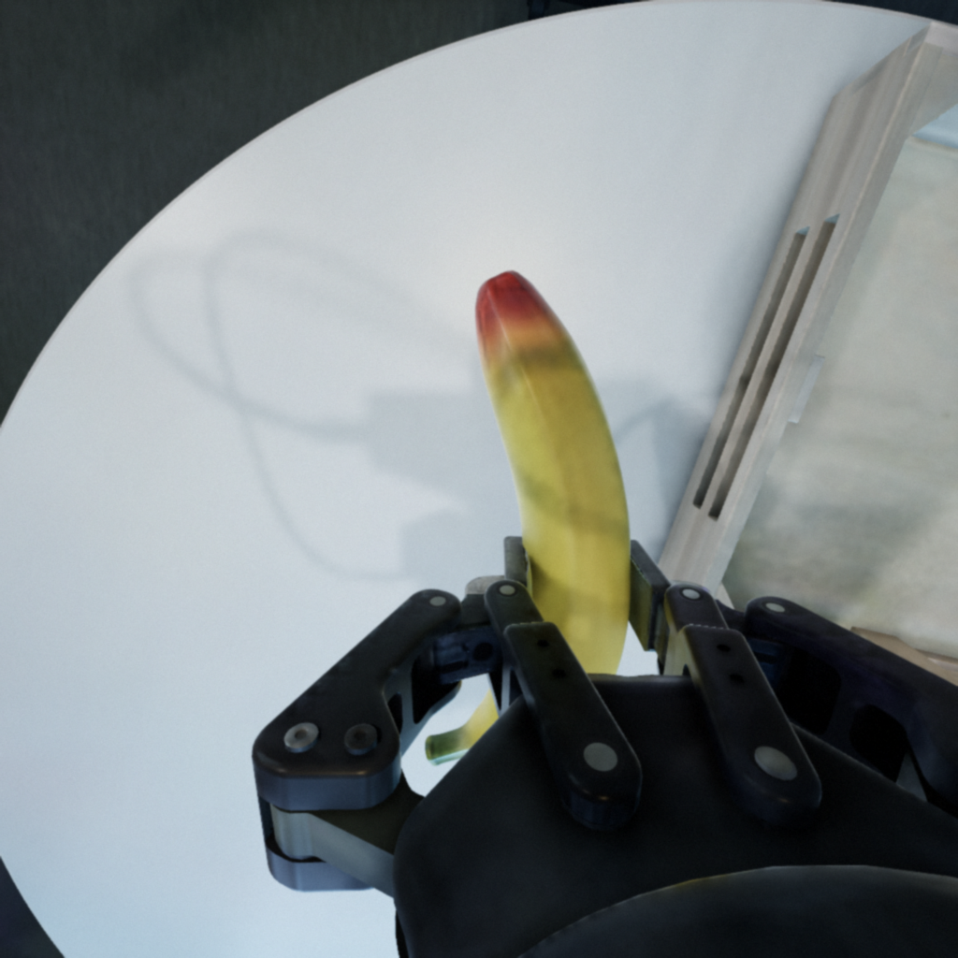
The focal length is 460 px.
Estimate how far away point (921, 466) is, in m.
0.269
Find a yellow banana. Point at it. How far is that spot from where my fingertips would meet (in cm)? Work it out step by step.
Where the fingertips would meet: at (568, 561), depth ≈ 17.0 cm
Yellow banana: at (570, 492), depth ≈ 13.2 cm
Ahead = object depth − fingertip depth = 13.2 − 17.0 = -3.8 cm
Right of the fingertips ≈ -0.7 cm
Down from the fingertips ≈ -2.6 cm
Total distance = √(ahead² + right² + down²) = √((-3.8)² + (-0.7)² + (-2.6)²) = 4.7 cm
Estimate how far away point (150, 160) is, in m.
0.909
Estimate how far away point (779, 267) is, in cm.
23.7
